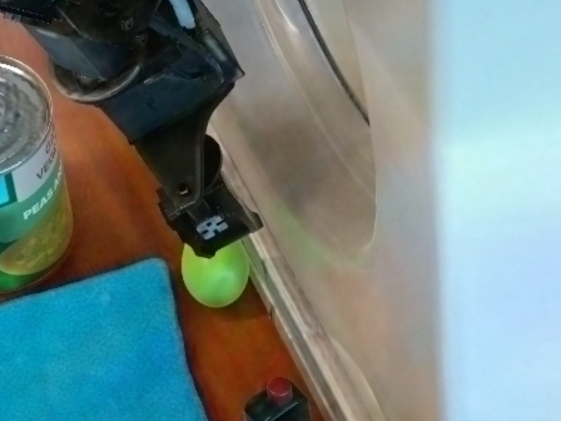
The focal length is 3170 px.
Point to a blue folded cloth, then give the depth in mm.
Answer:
[40, 391], 1289 mm

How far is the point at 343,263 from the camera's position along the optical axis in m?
1.177

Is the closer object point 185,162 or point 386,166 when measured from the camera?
point 386,166

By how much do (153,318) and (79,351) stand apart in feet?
0.109

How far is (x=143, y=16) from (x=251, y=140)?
0.116 metres

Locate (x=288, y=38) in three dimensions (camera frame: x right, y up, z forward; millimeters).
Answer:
(3, 69, 1270)

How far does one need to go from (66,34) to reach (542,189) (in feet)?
0.702

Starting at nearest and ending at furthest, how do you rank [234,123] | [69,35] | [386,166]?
1. [386,166]
2. [69,35]
3. [234,123]

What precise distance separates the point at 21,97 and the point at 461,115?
1.183ft

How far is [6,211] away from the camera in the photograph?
128.7 cm

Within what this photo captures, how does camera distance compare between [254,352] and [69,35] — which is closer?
[69,35]

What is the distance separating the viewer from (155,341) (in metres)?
1.298

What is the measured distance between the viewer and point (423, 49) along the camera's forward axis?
954mm

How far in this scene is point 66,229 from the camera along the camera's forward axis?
133.2 centimetres

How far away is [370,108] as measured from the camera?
1.047 m

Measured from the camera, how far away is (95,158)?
1371mm

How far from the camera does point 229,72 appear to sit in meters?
1.206

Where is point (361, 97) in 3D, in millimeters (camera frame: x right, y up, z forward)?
(32, 45, 1250)
